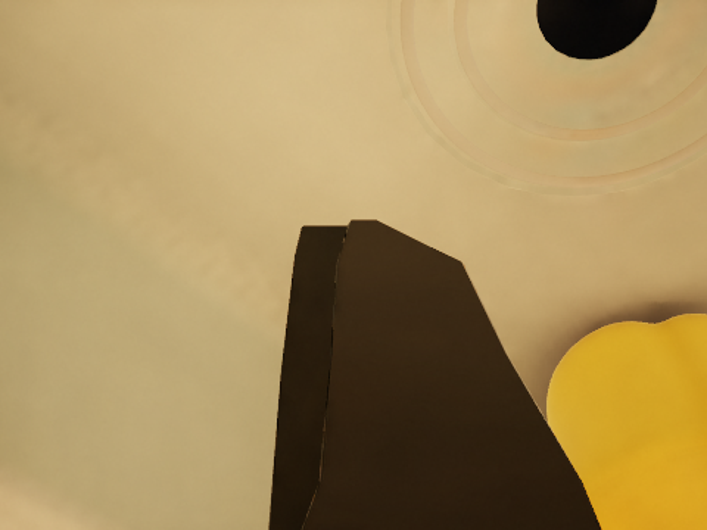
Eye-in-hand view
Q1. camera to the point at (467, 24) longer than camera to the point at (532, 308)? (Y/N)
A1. N

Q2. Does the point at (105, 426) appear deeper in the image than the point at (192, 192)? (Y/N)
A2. N

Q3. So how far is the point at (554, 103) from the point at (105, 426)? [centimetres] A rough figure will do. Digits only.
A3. 8

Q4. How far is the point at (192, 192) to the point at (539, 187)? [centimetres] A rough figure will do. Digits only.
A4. 6

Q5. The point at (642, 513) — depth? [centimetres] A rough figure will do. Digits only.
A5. 16

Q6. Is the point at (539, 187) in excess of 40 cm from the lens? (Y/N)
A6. N

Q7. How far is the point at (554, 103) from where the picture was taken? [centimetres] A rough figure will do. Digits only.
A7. 18

